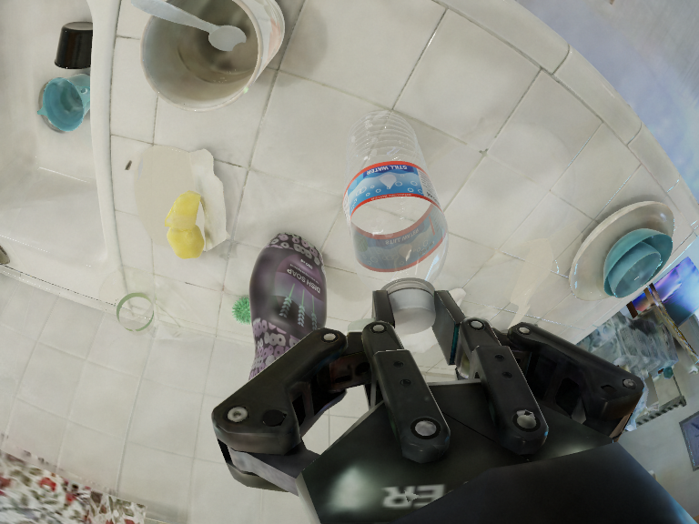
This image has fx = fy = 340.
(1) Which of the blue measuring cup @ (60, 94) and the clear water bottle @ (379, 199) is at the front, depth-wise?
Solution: I'd say the clear water bottle.
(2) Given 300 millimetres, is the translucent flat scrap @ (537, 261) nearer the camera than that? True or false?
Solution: False
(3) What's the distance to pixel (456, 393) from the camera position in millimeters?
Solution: It's 90 millimetres away.
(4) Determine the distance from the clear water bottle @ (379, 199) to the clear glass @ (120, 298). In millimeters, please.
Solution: Approximately 478 millimetres.
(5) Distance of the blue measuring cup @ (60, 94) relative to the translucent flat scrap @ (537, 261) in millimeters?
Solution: I'd say 824 millimetres.
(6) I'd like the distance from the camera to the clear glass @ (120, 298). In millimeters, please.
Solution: The clear glass @ (120, 298) sits about 454 millimetres away.
